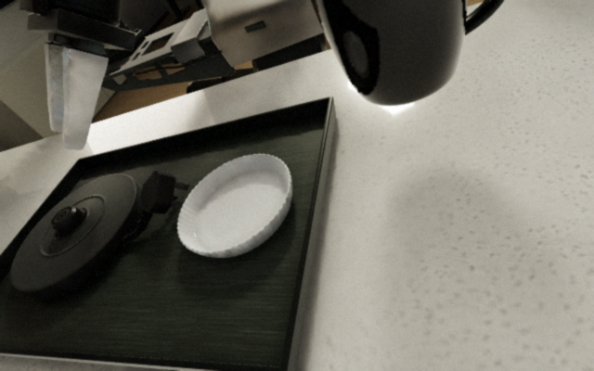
For this image, is the camera closer to the spot at (46,288) or not, when compared with the spot at (394,358)? no
For this image, is the camera closer to the white saucer located at (226,223) or not, when compared with the spot at (295,366)? no
For this image, is the camera closer to the spot at (206,315) or not, when compared with the spot at (247,183)? yes
What distance is the spot at (281,192) from the camera at? Roughly is fine. Say it as you would aloud. twenty-nine centimetres
How far is the white saucer located at (226,223) located from the spot at (206,315)? Roughly is fine. Say it as you would aloud. eight centimetres
quick q: the spot at (548,68) under 50 centimetres from the cam? yes
